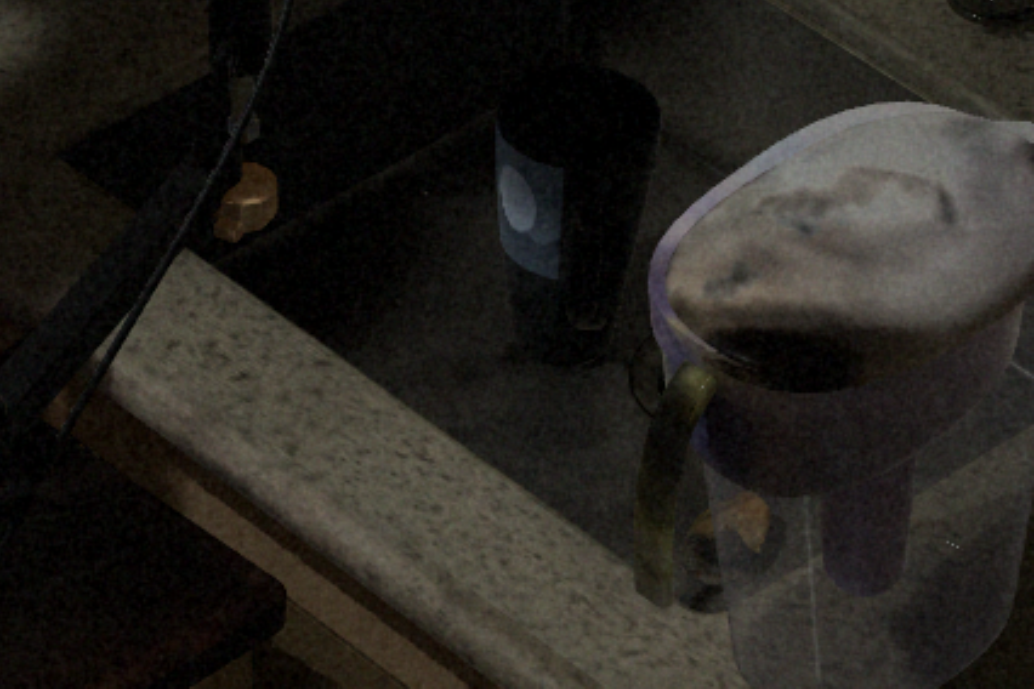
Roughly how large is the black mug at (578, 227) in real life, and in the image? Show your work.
Physical span ≈ 16.9 cm
Edges: (578, 66), (578, 366)
Span in the image = 366 - 66 = 300 px
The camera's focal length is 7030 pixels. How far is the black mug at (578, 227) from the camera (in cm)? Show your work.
Depth = focal length × physical span / span in the image = 7030 × 16.9 / 300 = 396.0 cm
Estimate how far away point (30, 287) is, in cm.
367.1
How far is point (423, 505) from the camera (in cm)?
352.0
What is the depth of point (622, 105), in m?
3.802
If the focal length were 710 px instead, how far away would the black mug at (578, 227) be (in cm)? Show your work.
Depth = focal length × physical span / span in the image = 710 × 16.9 / 300 = 40.0 cm
